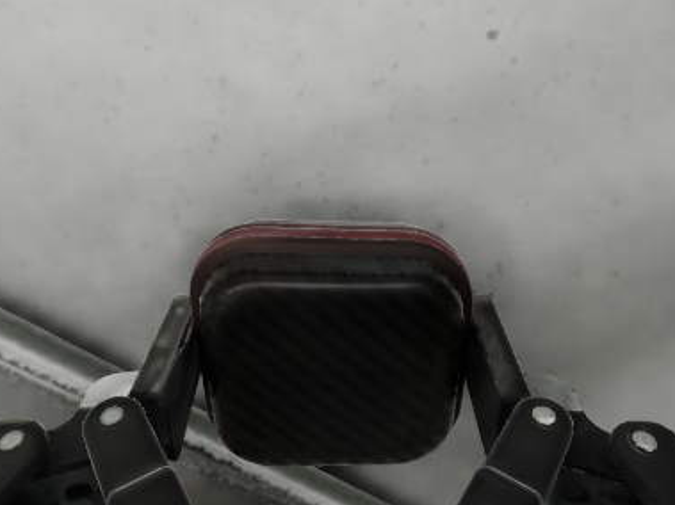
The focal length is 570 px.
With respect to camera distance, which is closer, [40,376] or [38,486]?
[38,486]

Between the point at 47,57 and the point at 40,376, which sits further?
the point at 40,376

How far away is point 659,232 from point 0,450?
176 millimetres

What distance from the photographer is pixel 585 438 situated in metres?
0.12

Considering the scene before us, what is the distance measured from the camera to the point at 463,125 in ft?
0.49

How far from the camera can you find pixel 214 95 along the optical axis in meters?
0.15

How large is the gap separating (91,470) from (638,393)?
7.03 inches

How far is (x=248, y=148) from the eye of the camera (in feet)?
0.51

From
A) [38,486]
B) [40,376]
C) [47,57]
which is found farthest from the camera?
[40,376]

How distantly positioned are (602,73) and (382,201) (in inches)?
2.65

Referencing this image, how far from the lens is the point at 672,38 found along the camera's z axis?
0.14 m

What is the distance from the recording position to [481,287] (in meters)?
0.18

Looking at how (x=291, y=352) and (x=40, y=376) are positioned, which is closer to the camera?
(x=291, y=352)

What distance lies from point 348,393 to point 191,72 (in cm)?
9.1

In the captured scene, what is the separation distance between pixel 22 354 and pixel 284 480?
96 millimetres

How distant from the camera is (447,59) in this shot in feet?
0.46

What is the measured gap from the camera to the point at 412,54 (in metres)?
0.14

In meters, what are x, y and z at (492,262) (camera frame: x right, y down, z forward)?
(0.048, 0.002, 0.175)

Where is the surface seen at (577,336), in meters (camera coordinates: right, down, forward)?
(0.080, 0.027, 0.192)

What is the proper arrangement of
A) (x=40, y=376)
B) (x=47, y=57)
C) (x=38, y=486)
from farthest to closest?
(x=40, y=376) > (x=47, y=57) > (x=38, y=486)

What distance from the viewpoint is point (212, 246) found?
14.0 cm

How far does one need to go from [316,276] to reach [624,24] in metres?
0.10

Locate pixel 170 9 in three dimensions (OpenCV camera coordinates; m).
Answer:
(-0.041, -0.059, 0.134)
